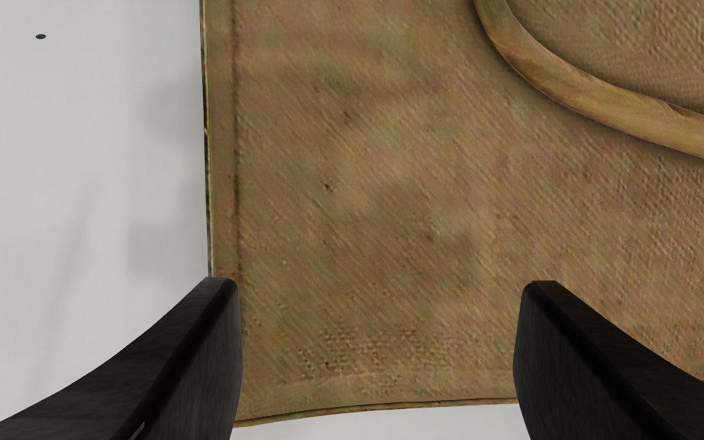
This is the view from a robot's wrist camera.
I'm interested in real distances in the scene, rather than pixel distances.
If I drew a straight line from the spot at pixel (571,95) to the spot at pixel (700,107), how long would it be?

2.3 inches

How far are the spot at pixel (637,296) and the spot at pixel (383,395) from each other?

4.8 inches

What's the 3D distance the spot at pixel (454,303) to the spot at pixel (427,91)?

3.6 inches

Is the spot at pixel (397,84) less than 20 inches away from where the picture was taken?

yes

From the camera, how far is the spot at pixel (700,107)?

11.1 inches

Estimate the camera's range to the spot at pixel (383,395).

11.2 inches

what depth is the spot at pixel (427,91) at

11.3 inches

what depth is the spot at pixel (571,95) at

10.7 inches

